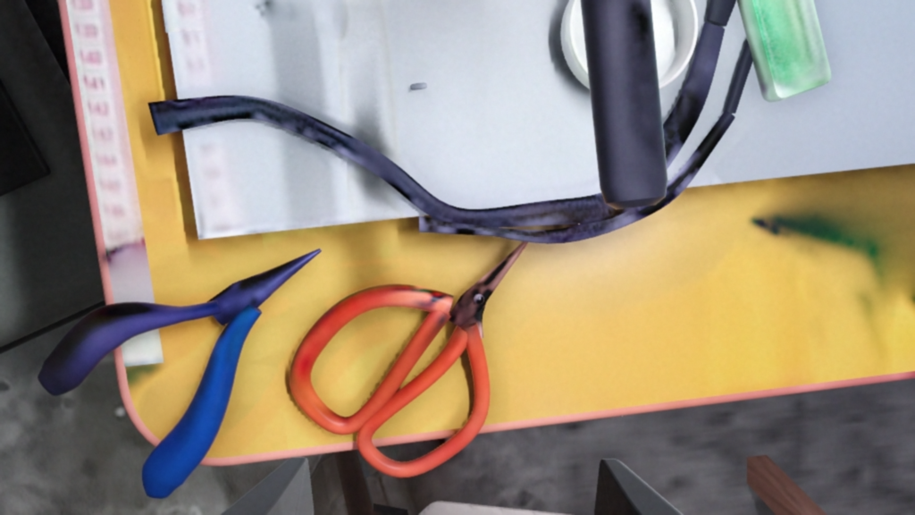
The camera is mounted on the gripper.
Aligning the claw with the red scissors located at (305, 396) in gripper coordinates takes 64 millimetres left and 82 millimetres down.
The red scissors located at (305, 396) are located 175 millimetres from the end effector's fingertips.
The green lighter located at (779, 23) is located 234 millimetres from the end effector's fingertips.
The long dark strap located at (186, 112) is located 190 millimetres from the end effector's fingertips.
